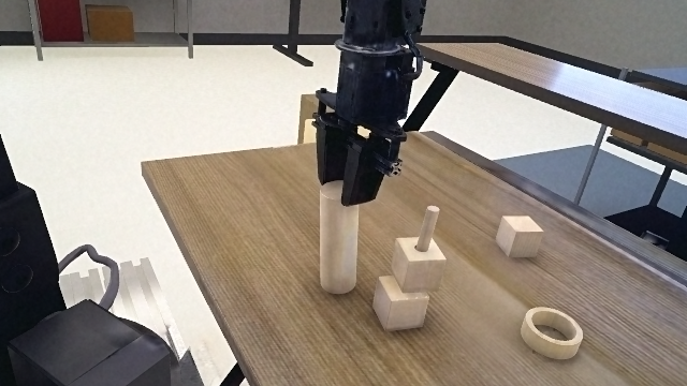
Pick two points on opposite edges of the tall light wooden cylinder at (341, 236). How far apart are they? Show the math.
Actual span ~ 2.9 cm
Endpoints: (320, 236), (357, 236)
Apparent span = 357 - 320 = 37 px
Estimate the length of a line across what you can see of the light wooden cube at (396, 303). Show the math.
Actual span ~ 4.1 cm
Endpoints: (373, 300), (426, 309)
Apparent span = sqrt((426 - 373)**2 + (309 - 300)**2) = 54 px
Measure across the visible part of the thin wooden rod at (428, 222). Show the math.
Actual span ~ 3.7 cm
Endpoints: (420, 251), (434, 205)
Apparent span = sqrt((434 - 420)**2 + (251 - 205)**2) = 48 px
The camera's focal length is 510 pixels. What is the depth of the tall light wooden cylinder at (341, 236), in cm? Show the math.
Distance = focal length * actual span / apparent span = 510 * 2.9 / 37 = 40.0 cm
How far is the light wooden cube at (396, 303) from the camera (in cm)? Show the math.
Distance = focal length * actual span / apparent span = 510 * 4.1 / 54 = 38.7 cm
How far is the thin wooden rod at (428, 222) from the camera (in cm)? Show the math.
Distance = focal length * actual span / apparent span = 510 * 3.7 / 48 = 39.3 cm
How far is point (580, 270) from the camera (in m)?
0.48
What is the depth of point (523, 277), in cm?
46.3
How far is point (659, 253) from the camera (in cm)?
51.7
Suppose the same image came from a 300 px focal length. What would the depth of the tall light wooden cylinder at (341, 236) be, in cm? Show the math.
Distance = focal length * actual span / apparent span = 300 * 2.9 / 37 = 23.5 cm
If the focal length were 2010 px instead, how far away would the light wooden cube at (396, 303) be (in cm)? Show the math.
Distance = focal length * actual span / apparent span = 2010 * 4.1 / 54 = 152.6 cm
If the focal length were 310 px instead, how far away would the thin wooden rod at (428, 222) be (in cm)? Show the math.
Distance = focal length * actual span / apparent span = 310 * 3.7 / 48 = 23.9 cm
